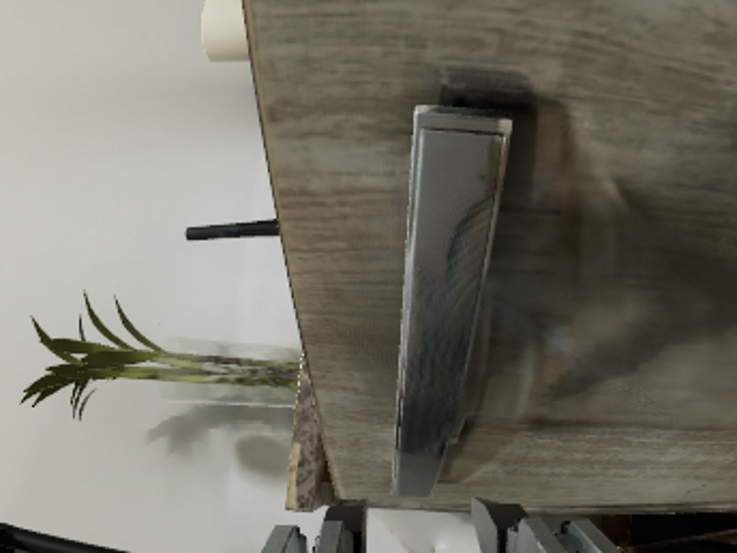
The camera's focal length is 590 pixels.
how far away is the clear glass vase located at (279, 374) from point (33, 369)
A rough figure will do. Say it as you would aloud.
forty-six centimetres

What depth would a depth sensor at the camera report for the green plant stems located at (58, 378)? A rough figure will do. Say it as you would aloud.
sixty-six centimetres

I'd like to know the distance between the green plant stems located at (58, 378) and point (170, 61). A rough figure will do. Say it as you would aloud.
fifty-eight centimetres

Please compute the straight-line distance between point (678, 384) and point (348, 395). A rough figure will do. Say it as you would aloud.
fourteen centimetres

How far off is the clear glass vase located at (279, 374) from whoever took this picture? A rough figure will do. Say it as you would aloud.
sixty-four centimetres

